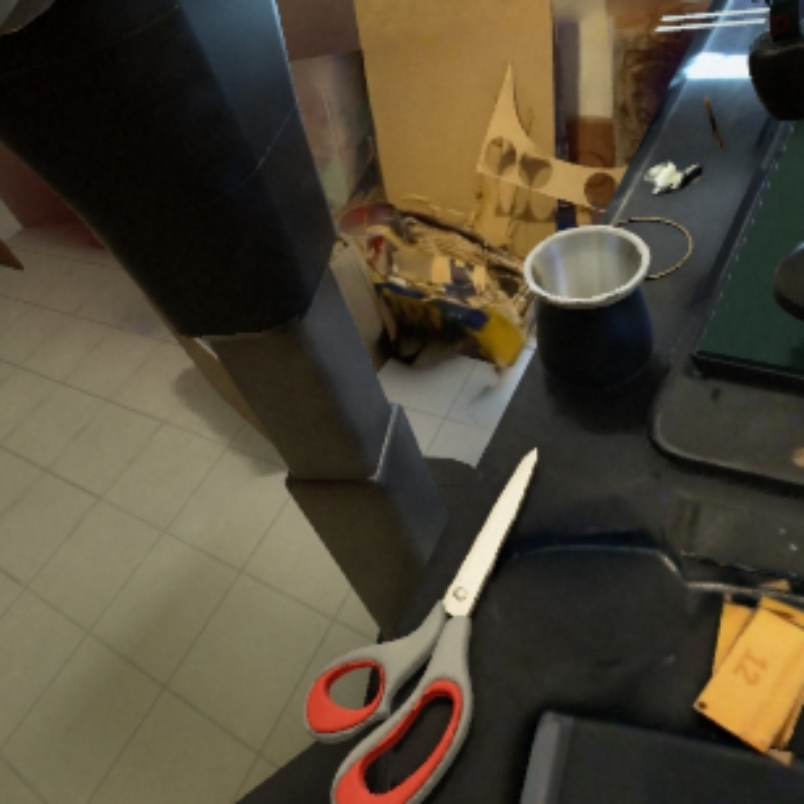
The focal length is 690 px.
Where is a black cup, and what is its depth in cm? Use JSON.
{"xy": [611, 305], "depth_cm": 45.2}
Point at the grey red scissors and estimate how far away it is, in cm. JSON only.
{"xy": [459, 595], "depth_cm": 42.3}
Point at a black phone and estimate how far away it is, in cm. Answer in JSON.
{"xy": [642, 789], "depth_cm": 32.9}
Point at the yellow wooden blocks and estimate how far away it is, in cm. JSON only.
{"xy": [776, 656], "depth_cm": 35.1}
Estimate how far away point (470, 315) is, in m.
1.603
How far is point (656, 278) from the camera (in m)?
0.575
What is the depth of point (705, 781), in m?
0.324
